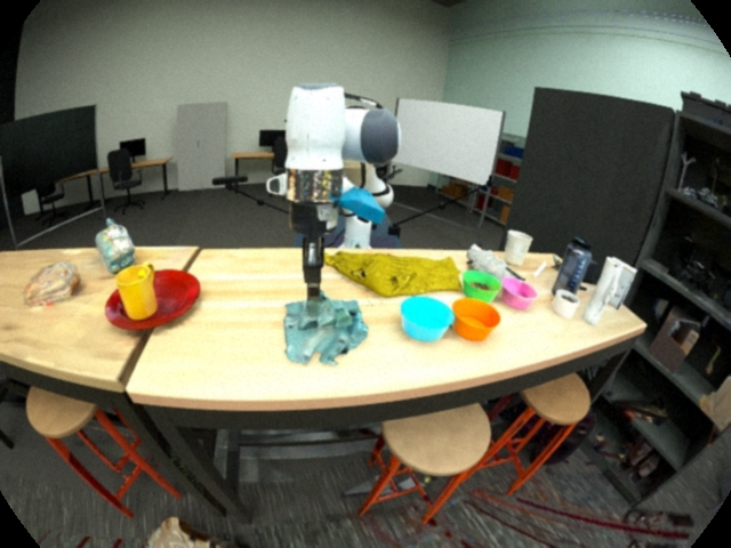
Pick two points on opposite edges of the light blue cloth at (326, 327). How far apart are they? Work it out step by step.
Actual size ≈ 17.4 cm
Edge pixels: (284, 327), (367, 327)
Size in the image = 367 - 284 = 83 px
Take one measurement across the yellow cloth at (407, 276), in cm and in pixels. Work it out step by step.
Actual size ≈ 33.7 cm
Edge pixels: (340, 273), (459, 279)
Size in the image = sqrt((459 - 340)^2 + (279 - 273)^2) = 119 px
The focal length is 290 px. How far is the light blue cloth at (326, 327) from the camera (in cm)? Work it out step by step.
Distance from the camera = focal length * actual size / size in the image = 290 * 17.4 / 83 = 60.8 cm
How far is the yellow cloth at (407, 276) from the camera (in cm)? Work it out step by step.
Distance from the camera = focal length * actual size / size in the image = 290 * 33.7 / 119 = 82.1 cm
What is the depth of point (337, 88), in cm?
34.8
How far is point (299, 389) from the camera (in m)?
0.456
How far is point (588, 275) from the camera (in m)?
0.974
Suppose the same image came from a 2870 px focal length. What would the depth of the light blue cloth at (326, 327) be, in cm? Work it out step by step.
Distance from the camera = focal length * actual size / size in the image = 2870 * 17.4 / 83 = 601.7 cm
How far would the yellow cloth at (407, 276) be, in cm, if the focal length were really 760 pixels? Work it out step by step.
Distance from the camera = focal length * actual size / size in the image = 760 * 33.7 / 119 = 215.2 cm
